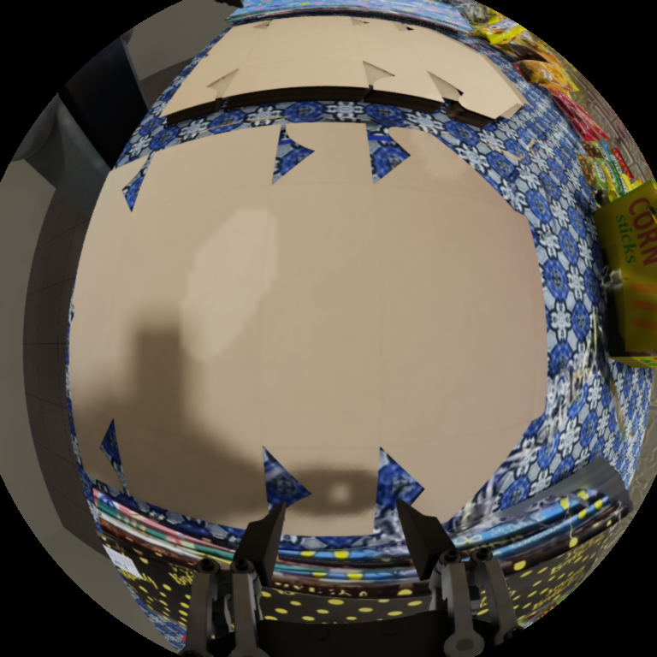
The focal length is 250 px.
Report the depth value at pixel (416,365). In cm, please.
14.1cm.
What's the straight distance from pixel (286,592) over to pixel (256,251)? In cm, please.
23.1cm.
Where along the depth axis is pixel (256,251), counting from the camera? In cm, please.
14.7cm.
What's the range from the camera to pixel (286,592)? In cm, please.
9.5cm.
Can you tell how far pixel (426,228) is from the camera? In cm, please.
14.9cm.
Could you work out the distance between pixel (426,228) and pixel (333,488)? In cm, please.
18.0cm.
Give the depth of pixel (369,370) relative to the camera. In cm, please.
14.1cm.
